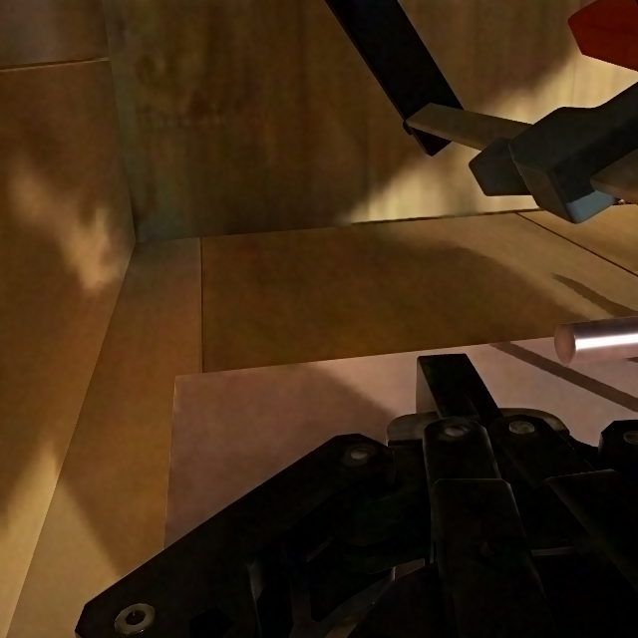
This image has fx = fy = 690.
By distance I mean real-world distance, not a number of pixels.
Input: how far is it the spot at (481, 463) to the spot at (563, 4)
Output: 1.005m
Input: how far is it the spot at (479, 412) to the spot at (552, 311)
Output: 0.493m
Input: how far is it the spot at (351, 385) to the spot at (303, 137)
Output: 0.782m
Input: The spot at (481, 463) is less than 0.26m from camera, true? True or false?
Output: true
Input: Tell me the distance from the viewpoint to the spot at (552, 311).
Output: 0.599m
